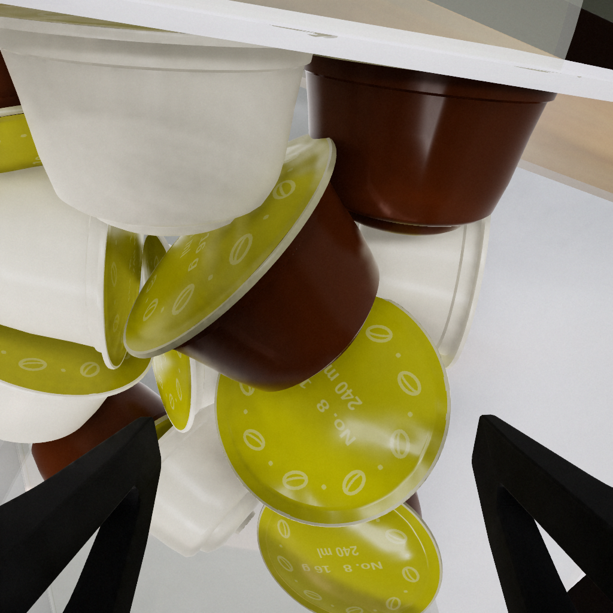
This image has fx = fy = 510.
**Point column 271, row 167 and point column 381, row 418: which one is nearer to the camera?
Options: point column 381, row 418 | point column 271, row 167**
point column 271, row 167

**How far away does the brown pod located at column 272, row 323 sit from the point where this was shot?
Options: 15.6cm | 8.7cm**
8.7cm

**Compare the depth of point column 339, row 263 and point column 415, row 365. Which is farther?
Options: point column 339, row 263 | point column 415, row 365**
point column 415, row 365

**how far between the brown pod located at column 272, row 323 and point column 415, row 365
Options: 4.4cm | 2.3cm | 0.6cm | 1.2cm**
4.4cm

**What is the depth value of point column 433, row 99?
Options: 8.1cm | 4.4cm**
8.1cm

**Is the gap between the camera and point column 331, row 101 smaller than 4cm?
Options: Yes | No**
No

**What distance is point column 113, row 440 from the camera at?
Options: 4.4cm | 9.5cm**
9.5cm

